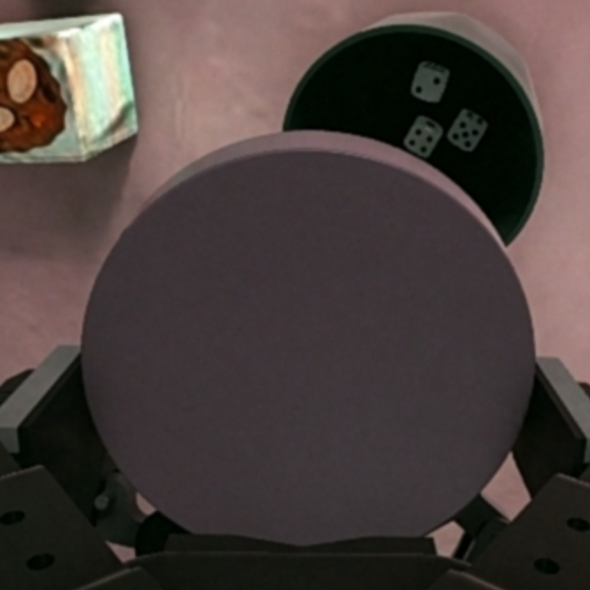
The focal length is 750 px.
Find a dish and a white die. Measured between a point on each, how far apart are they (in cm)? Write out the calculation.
Dish: pixel (406, 387), depth ≈ 13.6 cm
White die: pixel (422, 143), depth ≈ 27.2 cm
Offset across the image ≈ 7.2 cm
Depth offset = 27.2 - 13.6 = 13.6 cm
Straight-line distance = √(offset across the image² + depth offset²) = √(7.2² + 13.6²) = 15.4 cm
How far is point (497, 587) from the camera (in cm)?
7.0
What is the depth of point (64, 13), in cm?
29.6
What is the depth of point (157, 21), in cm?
29.0
